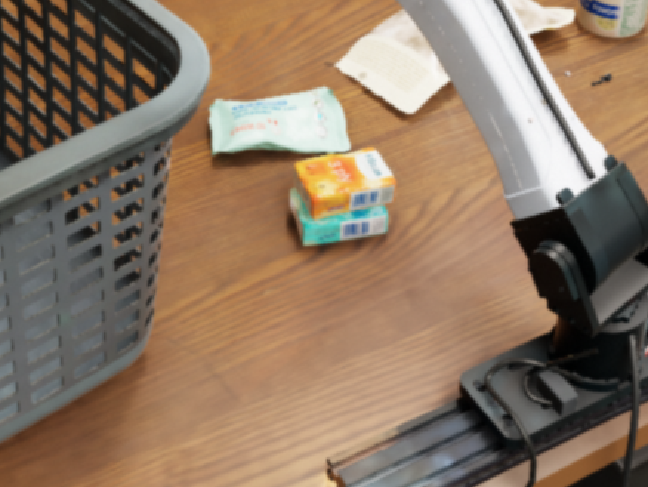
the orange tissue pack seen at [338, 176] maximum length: 0.08 m
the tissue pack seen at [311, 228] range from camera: 1.26 m
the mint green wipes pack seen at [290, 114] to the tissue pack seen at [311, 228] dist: 0.15 m
